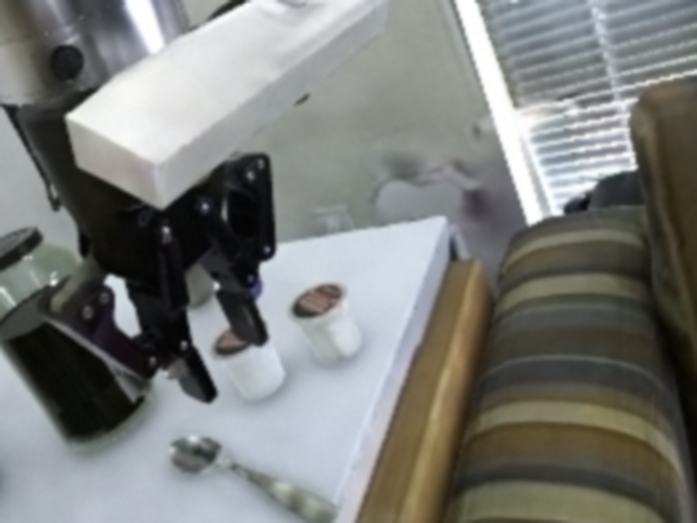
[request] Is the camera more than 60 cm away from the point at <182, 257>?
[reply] no
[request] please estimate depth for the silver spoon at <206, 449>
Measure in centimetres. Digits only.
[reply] 46.5
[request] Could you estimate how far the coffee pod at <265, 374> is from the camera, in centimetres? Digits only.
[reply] 48.9
